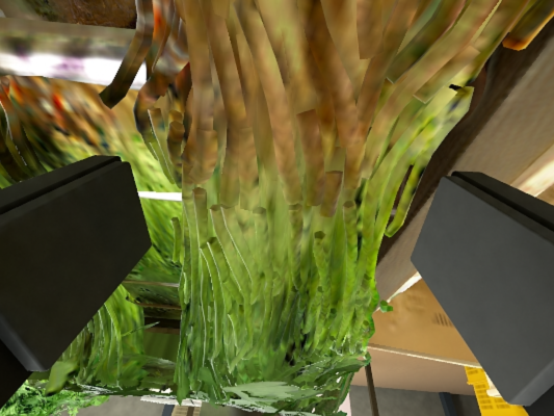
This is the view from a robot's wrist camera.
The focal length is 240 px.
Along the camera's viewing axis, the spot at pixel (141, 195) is 12.4 cm out.
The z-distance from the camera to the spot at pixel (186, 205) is 7.4 cm.
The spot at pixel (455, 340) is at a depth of 66.7 cm.
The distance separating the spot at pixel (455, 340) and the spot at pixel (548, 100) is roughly 83.6 cm.
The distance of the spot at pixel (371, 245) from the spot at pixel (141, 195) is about 11.3 cm.
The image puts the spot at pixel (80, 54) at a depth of 7.5 cm.
